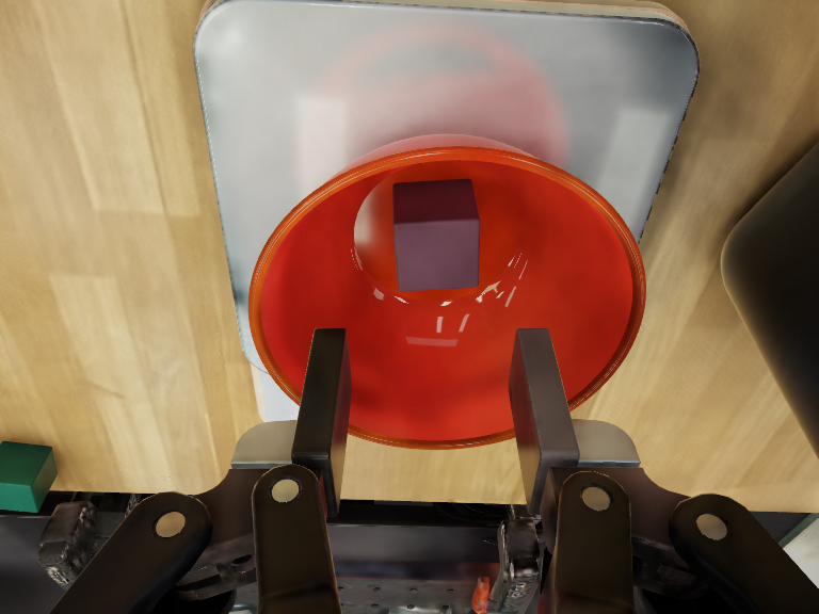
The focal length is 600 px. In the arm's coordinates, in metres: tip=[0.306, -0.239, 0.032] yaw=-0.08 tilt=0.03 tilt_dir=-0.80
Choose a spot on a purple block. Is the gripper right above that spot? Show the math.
Purple block: pixel (451, 215)
Where the gripper would land: (423, 256)
Error right in the image ~ 0.008 m
Error up in the image ~ 0.013 m
Image right, in the arm's axes = (cos(yaw), sin(yaw)) = (cos(-0.08), sin(-0.08)) = (0.997, -0.080)
Image up, in the arm's axes = (-sin(yaw), cos(yaw)) = (0.080, 0.997)
Move = error right * image right + error up * image up = 0.008 * (0.997, -0.080) + 0.013 * (0.080, 0.997) = (0.009, 0.012) m
Goal = tip + move = (0.306, -0.239) + (0.009, 0.012) = (0.315, -0.227) m
Distance to move = sqrt(0.009**2 + 0.012**2) = 0.015 m
Lined up (within 0.02 m)? 0.015 < 0.02, so yes
